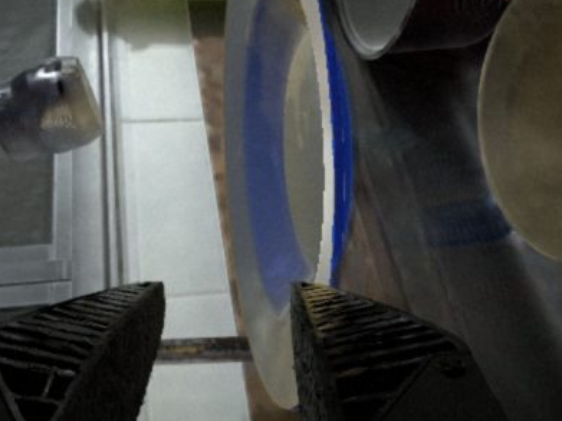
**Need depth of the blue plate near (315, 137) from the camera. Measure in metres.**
0.295 m from the camera.

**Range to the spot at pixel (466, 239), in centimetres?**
Close to 49.9 cm.

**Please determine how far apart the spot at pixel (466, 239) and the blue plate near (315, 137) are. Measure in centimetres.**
Estimated: 24.9 cm.

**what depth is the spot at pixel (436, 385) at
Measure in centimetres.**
About 9.7 cm.

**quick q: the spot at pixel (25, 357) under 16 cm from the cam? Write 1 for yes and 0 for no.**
1

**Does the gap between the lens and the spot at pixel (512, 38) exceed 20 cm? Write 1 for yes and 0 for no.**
1

